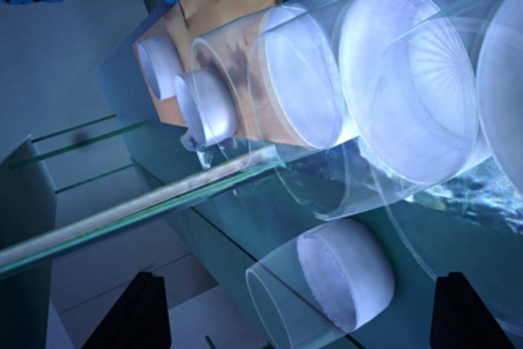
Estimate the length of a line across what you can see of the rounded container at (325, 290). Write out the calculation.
Real size ≈ 15.2 cm
Edge pixels: (297, 236), (347, 333)
Apparent size = sqrt((347 - 297)^2 + (333 - 236)^2) = 109 px
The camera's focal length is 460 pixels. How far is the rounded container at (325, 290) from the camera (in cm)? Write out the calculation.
Depth = focal length * real size / apparent size = 460 * 15.2 / 109 = 64.1 cm
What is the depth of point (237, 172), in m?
1.202
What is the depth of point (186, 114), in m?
1.056
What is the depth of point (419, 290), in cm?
62.9
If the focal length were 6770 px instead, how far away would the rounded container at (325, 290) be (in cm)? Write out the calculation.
Depth = focal length * real size / apparent size = 6770 * 15.2 / 109 = 944.1 cm
